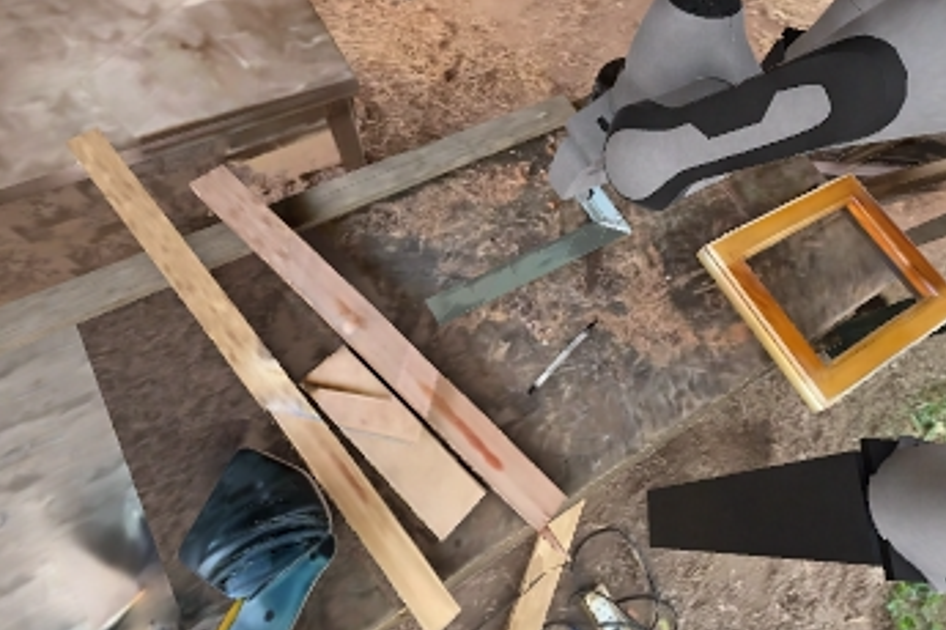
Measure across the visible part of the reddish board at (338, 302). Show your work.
True size ≈ 59.7 cm
Edges: (207, 172), (553, 515)
Size in pixels = √((553 − 207)² + (515 − 172)²) = 487 px
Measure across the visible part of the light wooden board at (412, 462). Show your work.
True size ≈ 24.3 cm
Edges: (318, 364), (465, 517)
Size in pixels = √((465 − 318)² + (517 − 364)²) = 212 px
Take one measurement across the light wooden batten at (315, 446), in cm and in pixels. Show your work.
True size ≈ 71.9 cm
Edges: (85, 132), (446, 624)
Size in pixels = √((446 − 85)² + (624 − 132)²) = 610 px
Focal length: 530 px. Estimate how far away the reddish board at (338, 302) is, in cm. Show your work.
Depth = focal length × true size ÷ size in pixels = 530 × 59.7 ÷ 487 = 65.0 cm
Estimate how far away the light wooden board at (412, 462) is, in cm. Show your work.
Depth = focal length × true size ÷ size in pixels = 530 × 24.3 ÷ 212 = 60.8 cm
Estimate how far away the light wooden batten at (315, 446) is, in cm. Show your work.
Depth = focal length × true size ÷ size in pixels = 530 × 71.9 ÷ 610 = 62.5 cm
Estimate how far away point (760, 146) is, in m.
0.375
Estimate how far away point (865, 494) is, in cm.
68.2
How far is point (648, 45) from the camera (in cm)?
50.0
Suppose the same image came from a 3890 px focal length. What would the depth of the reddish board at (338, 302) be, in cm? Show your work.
Depth = focal length × true size ÷ size in pixels = 3890 × 59.7 ÷ 487 = 476.9 cm
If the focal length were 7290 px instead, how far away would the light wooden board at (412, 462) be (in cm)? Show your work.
Depth = focal length × true size ÷ size in pixels = 7290 × 24.3 ÷ 212 = 835.6 cm
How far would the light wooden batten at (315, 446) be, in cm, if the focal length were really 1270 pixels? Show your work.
Depth = focal length × true size ÷ size in pixels = 1270 × 71.9 ÷ 610 = 149.7 cm
